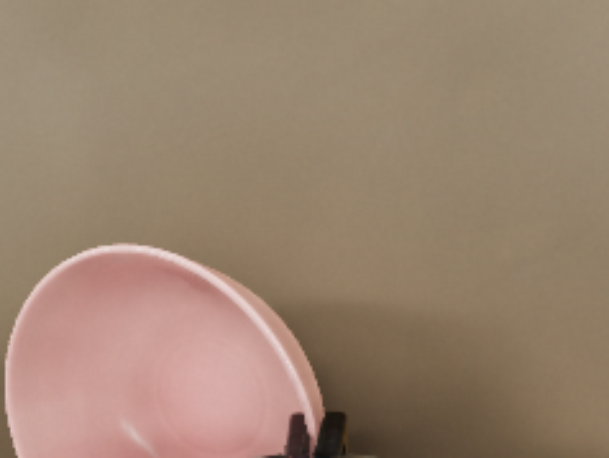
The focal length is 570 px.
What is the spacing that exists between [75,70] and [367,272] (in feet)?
0.59

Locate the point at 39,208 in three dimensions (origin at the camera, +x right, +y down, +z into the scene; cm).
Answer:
(-14.0, -1.1, 28.1)

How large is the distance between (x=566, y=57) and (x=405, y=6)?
6.5 cm

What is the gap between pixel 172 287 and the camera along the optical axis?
20.4 centimetres

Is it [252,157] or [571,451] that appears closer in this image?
[571,451]

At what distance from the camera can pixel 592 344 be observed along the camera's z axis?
7.31 inches

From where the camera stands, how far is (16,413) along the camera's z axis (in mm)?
184

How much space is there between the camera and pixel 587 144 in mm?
186

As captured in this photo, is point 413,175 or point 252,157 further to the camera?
point 252,157

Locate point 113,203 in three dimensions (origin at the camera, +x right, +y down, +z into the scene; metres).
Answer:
(-0.091, -0.012, 0.261)

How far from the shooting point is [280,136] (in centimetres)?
22.9

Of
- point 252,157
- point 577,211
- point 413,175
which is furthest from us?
point 252,157

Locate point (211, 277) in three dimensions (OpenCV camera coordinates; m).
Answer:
(-0.026, 0.013, 0.155)

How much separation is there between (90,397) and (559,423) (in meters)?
0.18

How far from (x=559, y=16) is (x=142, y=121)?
0.18 metres

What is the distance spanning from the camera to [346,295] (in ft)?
0.72

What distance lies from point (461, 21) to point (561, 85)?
4.5 centimetres

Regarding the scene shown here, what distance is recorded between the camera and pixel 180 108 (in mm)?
247

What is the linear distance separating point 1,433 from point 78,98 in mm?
205

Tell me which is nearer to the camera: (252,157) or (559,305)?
(559,305)

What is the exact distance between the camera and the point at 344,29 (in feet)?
0.72

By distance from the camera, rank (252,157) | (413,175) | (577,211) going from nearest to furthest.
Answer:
(577,211) < (413,175) < (252,157)

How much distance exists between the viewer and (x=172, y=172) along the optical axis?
0.815 ft
